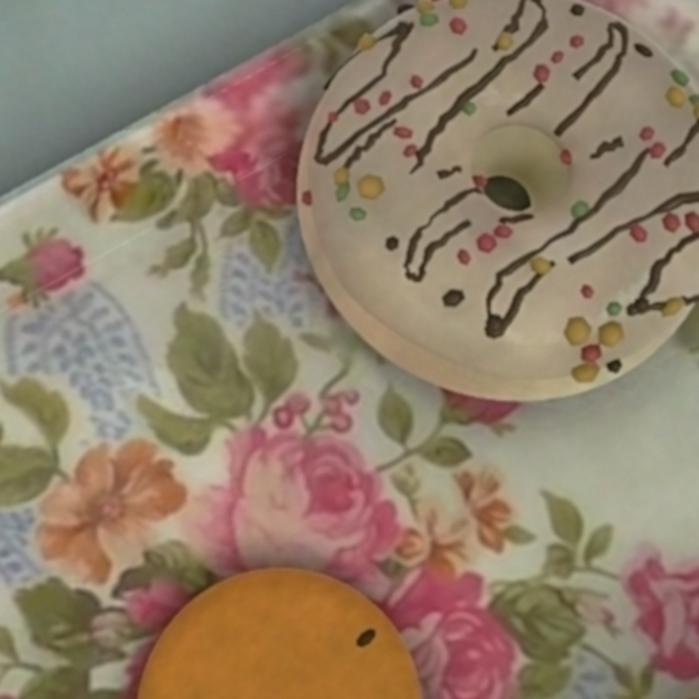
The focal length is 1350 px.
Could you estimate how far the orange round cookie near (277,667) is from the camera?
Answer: Estimated at 209mm.
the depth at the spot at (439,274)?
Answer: Approximately 212mm.
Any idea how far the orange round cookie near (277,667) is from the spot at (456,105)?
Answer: Around 94mm.
